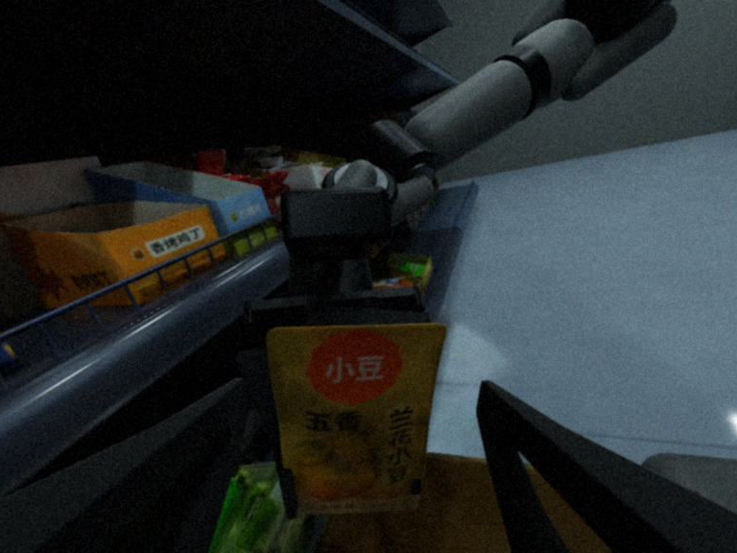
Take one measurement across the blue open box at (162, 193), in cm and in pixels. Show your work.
Real size ~ 22.9 cm
Edge pixels: (86, 176), (266, 217)
Size in pixels = sqrt((266 - 86)**2 + (217 - 176)**2) = 185 px
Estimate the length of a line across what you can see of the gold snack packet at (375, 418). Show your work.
Real size ~ 6.4 cm
Edge pixels: (278, 421), (429, 417)
Size in pixels = sqrt((429 - 278)**2 + (421 - 417)**2) = 151 px
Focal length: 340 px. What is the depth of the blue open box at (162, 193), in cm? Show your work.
Distance = focal length * real size / size in pixels = 340 * 22.9 / 185 = 42.1 cm
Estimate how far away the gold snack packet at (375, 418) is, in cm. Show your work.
Distance = focal length * real size / size in pixels = 340 * 6.4 / 151 = 14.4 cm
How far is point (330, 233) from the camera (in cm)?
12.6
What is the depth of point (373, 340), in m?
0.12
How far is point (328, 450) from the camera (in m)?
0.15
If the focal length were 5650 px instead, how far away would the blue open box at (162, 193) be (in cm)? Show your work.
Distance = focal length * real size / size in pixels = 5650 * 22.9 / 185 = 699.4 cm
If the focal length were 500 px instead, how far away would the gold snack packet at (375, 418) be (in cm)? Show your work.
Distance = focal length * real size / size in pixels = 500 * 6.4 / 151 = 21.2 cm
